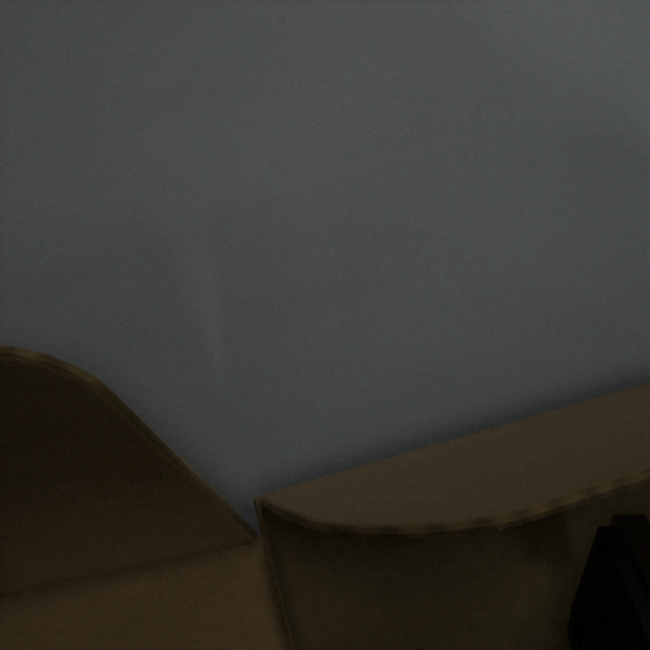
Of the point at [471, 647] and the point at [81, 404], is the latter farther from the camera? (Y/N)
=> N
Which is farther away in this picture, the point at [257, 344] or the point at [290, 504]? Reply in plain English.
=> Of the point at [257, 344] and the point at [290, 504], the camera is farther from the point at [257, 344].
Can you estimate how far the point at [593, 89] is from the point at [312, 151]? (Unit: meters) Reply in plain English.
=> Taking depth into account, the point at [312, 151] and the point at [593, 89] are 0.049 meters apart.
